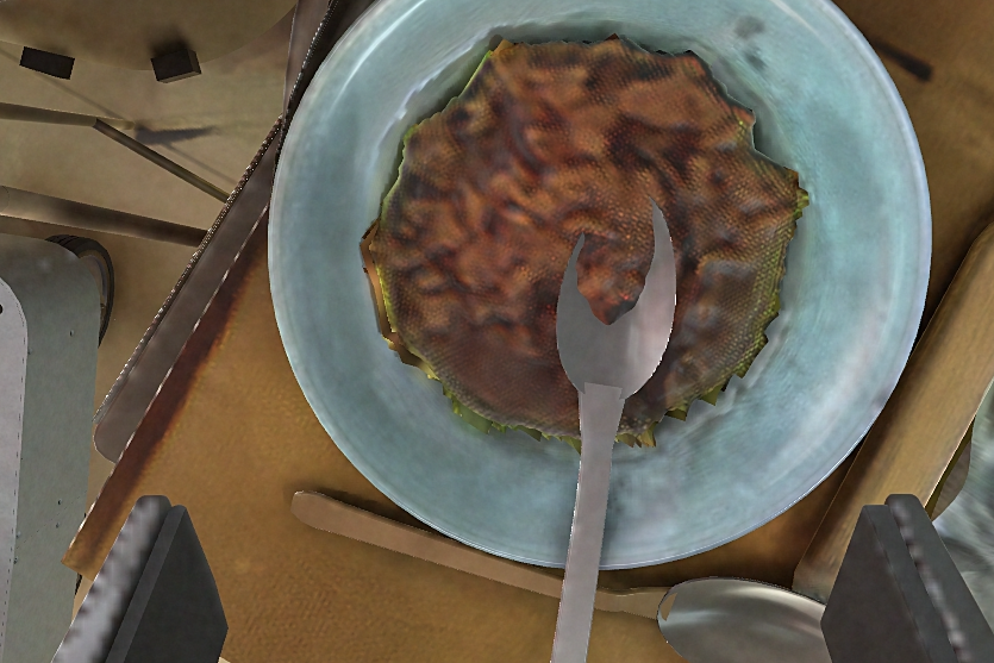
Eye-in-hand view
Is my hand nearer to the mesh sieve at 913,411 or to the spoon at 608,379? Reply in plain English. Considering the mesh sieve and the spoon at 608,379, the one nearest the gripper tips turns out to be the spoon.
Exercise: find the lateral displacement from the fingertips to the cooked minced food at 489,268. Reply in plain English. Lining my fingers up with the cooked minced food at 489,268 takes a sideways move of 10 millimeters left.
How far should the end effector advance along its axis to be level with pixel 512,408? Reply in plain English. In the gripper's forward direction, the gap from the tips to pixel 512,408 measures 113 millimeters.
How far does the TCP still need to travel forward to reach the level of the cooked minced food at 489,268? Reply in plain English. The gripper's remaining advance to be level with the cooked minced food at 489,268 is 129 millimeters.
What's the horizontal offset of pixel 512,408 from the tool tip in this view? Reply in plain English. I need to move sideways to line up with pixel 512,408, and the move is 3 millimeters left.
